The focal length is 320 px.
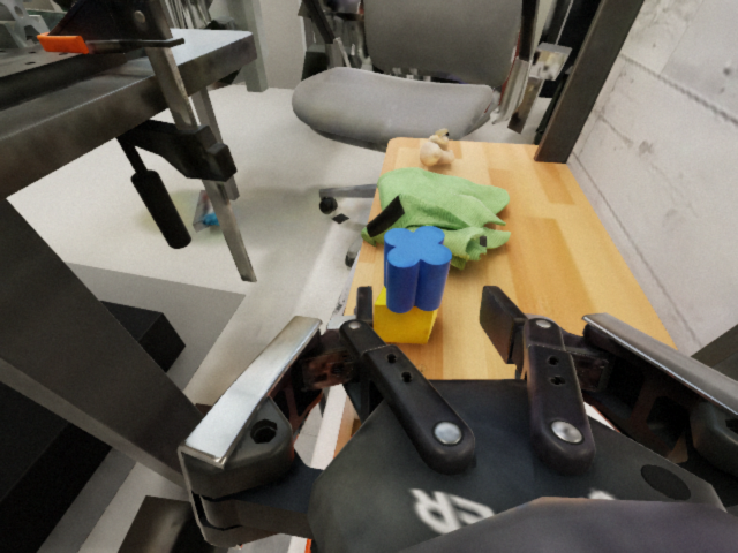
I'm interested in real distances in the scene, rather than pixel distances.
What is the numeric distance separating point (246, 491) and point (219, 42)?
0.391m

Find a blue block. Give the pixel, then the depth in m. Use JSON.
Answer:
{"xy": [415, 282], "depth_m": 0.189}

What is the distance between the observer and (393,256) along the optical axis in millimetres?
181

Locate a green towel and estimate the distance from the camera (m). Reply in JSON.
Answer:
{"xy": [441, 199], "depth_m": 0.301}

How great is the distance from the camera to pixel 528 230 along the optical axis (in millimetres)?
329

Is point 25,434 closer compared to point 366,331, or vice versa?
point 366,331

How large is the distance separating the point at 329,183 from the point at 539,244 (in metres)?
1.338

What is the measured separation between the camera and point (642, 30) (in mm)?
310

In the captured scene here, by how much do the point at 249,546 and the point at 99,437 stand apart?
1.330 feet

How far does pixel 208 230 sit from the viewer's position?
126.6 cm

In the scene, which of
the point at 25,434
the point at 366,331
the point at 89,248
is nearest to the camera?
the point at 366,331

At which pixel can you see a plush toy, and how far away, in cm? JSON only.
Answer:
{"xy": [435, 143], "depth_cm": 41.9}

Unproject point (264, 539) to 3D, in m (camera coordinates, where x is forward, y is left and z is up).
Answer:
(0.604, 0.195, -0.492)

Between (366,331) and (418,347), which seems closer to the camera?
(366,331)

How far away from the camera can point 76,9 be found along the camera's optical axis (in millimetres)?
212

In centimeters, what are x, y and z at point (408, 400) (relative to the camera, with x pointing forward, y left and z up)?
(7.9, -1.0, -3.0)

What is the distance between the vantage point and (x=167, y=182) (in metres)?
1.526

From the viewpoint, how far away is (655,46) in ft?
0.953

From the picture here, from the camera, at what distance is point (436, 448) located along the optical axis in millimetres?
67

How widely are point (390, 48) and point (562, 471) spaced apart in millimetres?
1320
